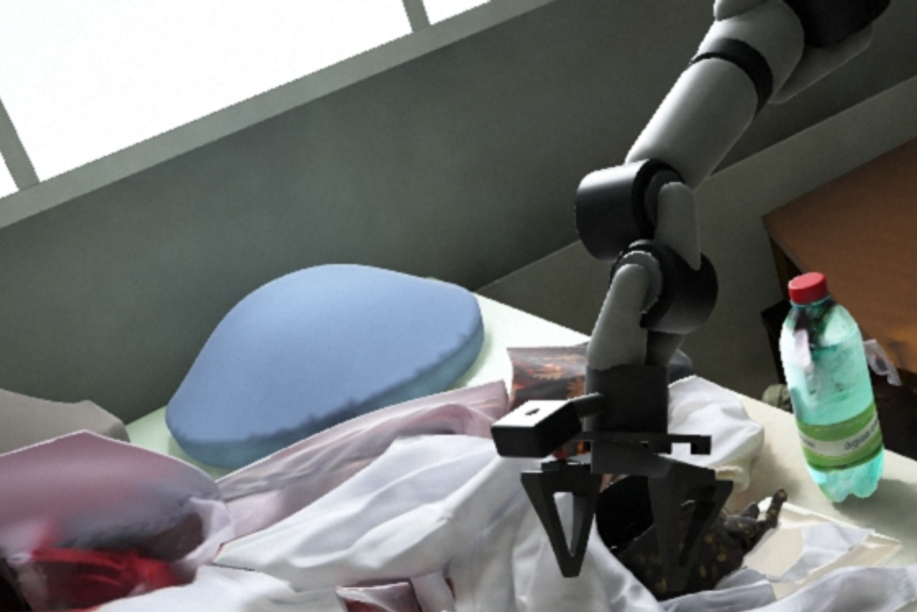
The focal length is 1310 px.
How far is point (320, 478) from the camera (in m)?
1.277
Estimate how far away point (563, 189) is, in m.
2.126
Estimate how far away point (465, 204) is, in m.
2.049
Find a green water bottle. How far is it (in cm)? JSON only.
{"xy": [848, 447], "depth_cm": 110.9}
